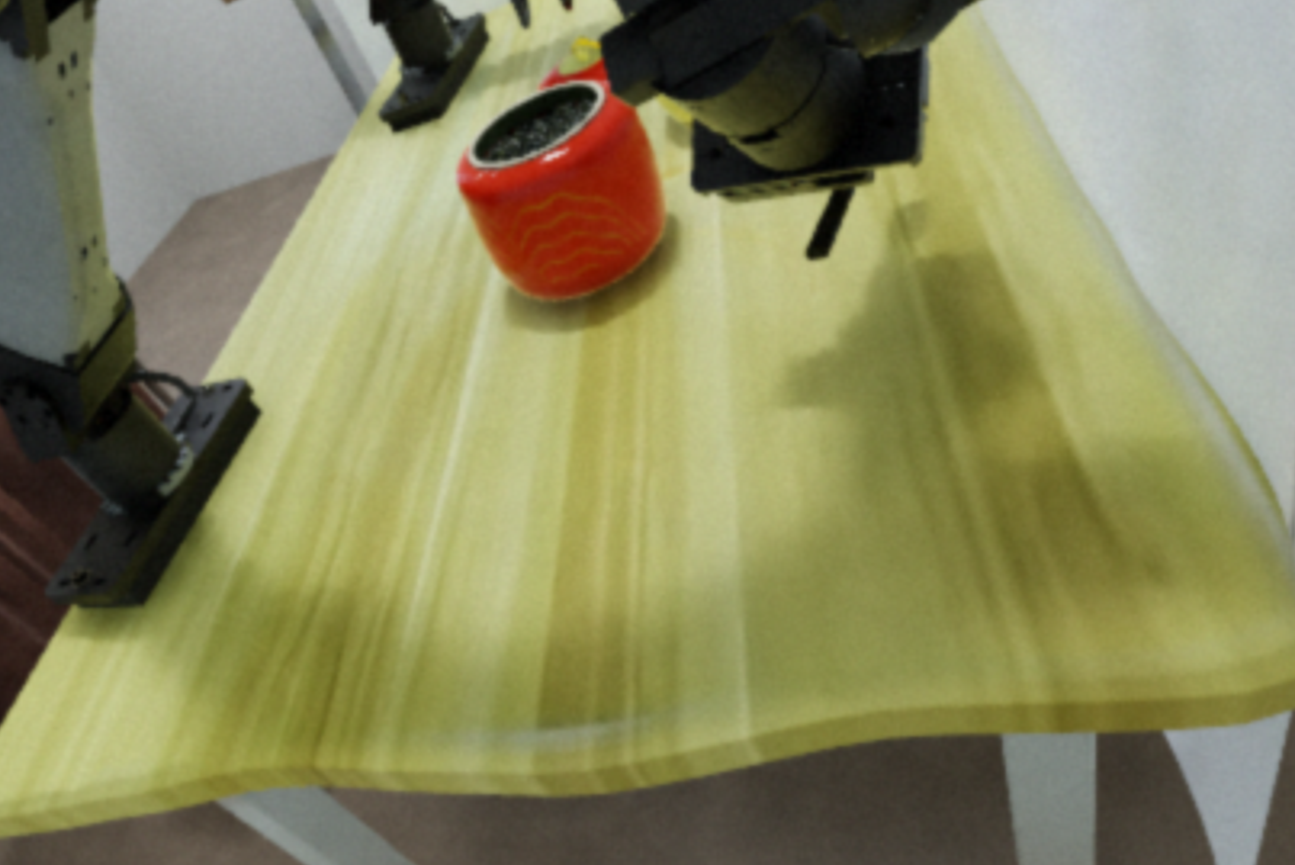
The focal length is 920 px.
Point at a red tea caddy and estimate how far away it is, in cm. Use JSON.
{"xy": [576, 197], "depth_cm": 55.6}
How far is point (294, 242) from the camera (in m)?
0.900
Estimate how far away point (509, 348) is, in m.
0.610
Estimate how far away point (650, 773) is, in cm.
37.6
